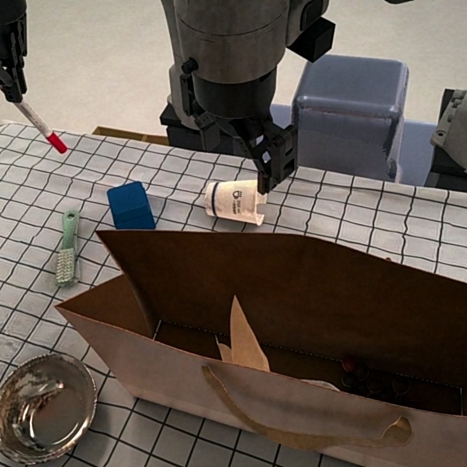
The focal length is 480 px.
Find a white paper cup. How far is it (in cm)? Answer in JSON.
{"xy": [218, 194], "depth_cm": 75.5}
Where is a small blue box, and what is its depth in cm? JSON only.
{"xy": [134, 217], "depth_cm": 76.9}
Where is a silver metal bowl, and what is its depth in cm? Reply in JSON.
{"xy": [52, 401], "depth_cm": 64.0}
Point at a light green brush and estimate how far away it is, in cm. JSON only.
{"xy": [67, 259], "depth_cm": 76.9}
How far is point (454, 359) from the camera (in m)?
0.499
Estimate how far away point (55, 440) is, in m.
0.608
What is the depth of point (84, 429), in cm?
56.9
